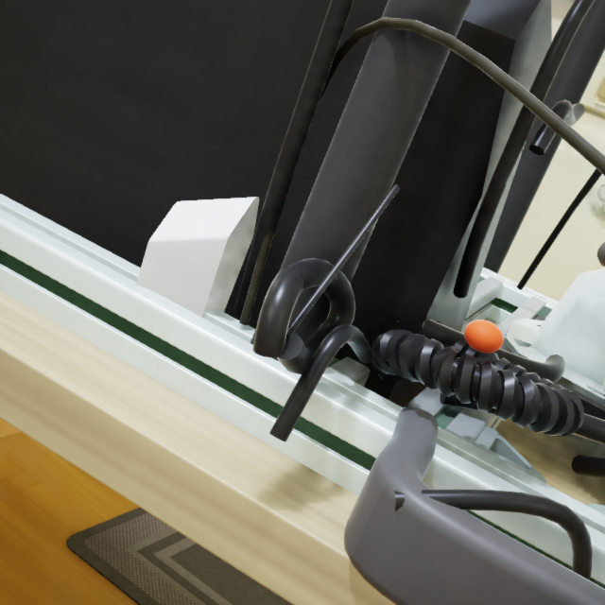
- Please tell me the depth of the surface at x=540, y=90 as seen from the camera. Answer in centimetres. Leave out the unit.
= 41.3
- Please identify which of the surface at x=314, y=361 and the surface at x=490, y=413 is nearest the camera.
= surface at x=314, y=361
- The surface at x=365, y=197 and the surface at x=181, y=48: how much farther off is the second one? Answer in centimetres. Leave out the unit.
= 8.1
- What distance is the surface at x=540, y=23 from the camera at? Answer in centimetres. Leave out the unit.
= 44.4
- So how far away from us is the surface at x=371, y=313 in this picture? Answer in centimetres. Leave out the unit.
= 47.0
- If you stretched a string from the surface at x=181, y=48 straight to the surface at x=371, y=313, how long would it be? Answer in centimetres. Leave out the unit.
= 17.6
